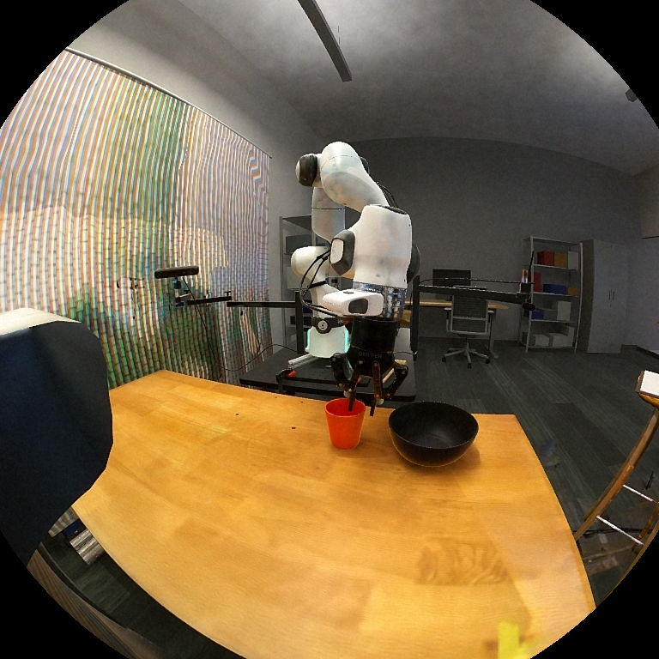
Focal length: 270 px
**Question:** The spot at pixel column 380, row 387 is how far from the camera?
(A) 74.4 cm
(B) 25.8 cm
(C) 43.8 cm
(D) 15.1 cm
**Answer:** (C) 43.8 cm

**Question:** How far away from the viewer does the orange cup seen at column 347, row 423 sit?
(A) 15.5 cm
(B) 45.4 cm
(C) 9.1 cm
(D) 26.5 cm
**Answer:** (B) 45.4 cm

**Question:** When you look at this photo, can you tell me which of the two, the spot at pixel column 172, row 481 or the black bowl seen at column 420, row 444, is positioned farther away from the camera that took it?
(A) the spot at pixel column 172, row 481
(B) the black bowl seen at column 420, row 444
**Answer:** (B) the black bowl seen at column 420, row 444

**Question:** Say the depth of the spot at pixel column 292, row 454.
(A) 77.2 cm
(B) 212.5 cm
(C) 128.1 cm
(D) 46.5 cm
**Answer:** (D) 46.5 cm

